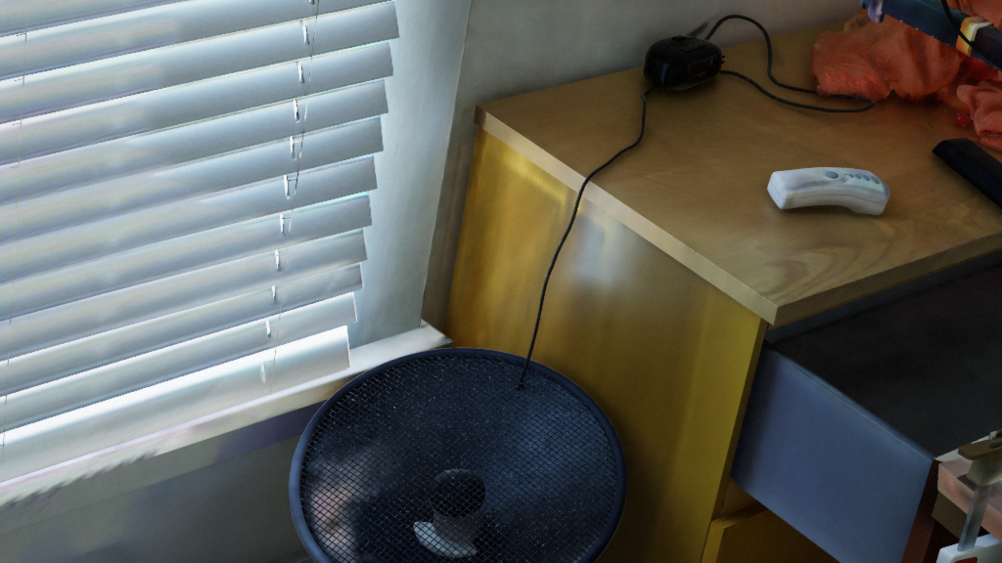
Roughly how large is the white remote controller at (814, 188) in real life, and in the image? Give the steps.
True size: about 13.0 cm
Edges: (768, 185), (889, 193)
Apparent size = sqrt((889 - 768)^2 + (193 - 185)^2) = 121 px
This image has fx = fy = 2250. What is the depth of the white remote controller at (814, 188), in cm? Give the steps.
Distance = focal length * true size / apparent size = 2250 * 13.0 / 121 = 241.7 cm
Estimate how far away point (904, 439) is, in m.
2.19
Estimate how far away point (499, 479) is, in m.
2.37
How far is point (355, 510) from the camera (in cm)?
242.2
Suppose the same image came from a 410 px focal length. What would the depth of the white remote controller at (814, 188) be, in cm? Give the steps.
Distance = focal length * true size / apparent size = 410 * 13.0 / 121 = 44.0 cm
